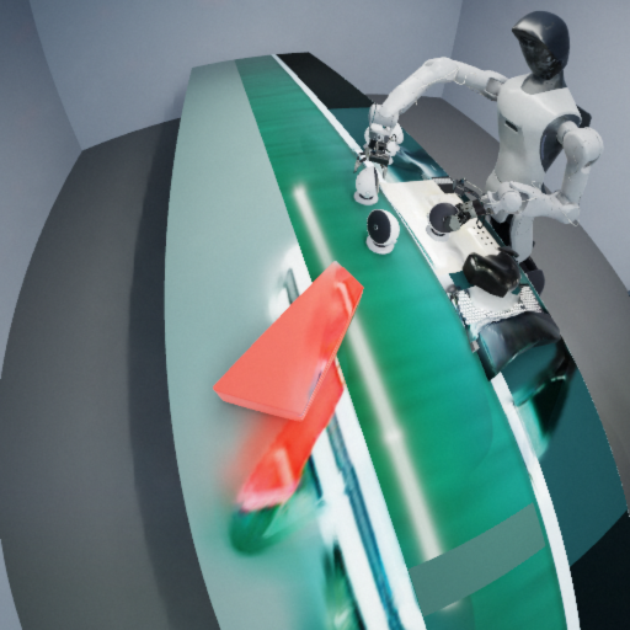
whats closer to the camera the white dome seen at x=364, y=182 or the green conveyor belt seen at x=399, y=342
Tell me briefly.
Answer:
The green conveyor belt.
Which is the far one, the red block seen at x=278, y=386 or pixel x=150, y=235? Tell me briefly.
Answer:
Pixel x=150, y=235, I'd say.
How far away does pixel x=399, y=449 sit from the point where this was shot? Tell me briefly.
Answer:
Pixel x=399, y=449 sits about 70.1cm away.
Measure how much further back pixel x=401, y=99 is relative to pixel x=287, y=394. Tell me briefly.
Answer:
My estimate is 20.5cm.
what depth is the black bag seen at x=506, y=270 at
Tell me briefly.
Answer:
The depth is 92.8cm.
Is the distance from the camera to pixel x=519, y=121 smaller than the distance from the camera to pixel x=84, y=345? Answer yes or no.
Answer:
Yes.
